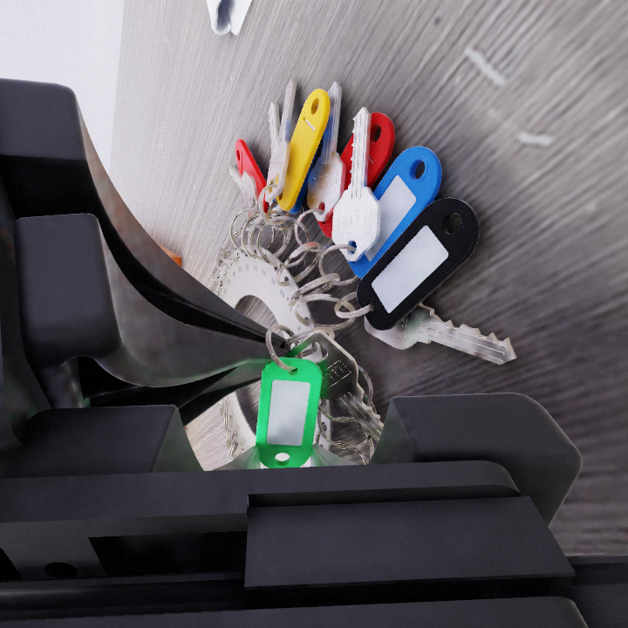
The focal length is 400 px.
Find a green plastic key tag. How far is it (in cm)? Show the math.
Location: (276, 433)
Endpoints: (258, 410), (316, 416)
Span in pixels = sqrt((316 - 258)^2 + (416 - 410)^2) = 58 px
Physical span ≈ 2.2 cm
Depth = focal length * physical span / span in pixels = 400 * 2.2 / 58 = 15.2 cm
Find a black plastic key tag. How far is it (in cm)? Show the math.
Location: (434, 257)
Endpoints: (364, 315), (471, 208)
Span in pixels = sqrt((471 - 364)^2 + (315 - 208)^2) = 151 px
Physical span ≈ 4.9 cm
Depth = focal length * physical span / span in pixels = 400 * 4.9 / 151 = 13.0 cm
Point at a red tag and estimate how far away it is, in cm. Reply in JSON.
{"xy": [378, 163], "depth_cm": 14.0}
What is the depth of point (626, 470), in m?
0.09
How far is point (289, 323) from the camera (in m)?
0.19
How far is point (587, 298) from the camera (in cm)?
9.4
